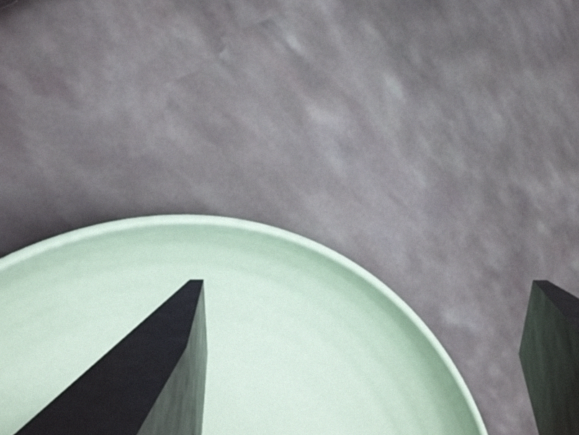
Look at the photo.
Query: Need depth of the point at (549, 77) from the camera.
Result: Roughly 30.1 cm.
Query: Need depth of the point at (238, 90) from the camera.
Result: Roughly 22.9 cm.
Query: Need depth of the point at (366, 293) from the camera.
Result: Roughly 21.3 cm.
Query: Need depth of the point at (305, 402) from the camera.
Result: Roughly 22.2 cm.
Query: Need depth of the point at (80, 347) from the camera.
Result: Roughly 19.0 cm.
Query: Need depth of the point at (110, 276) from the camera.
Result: Roughly 18.9 cm.
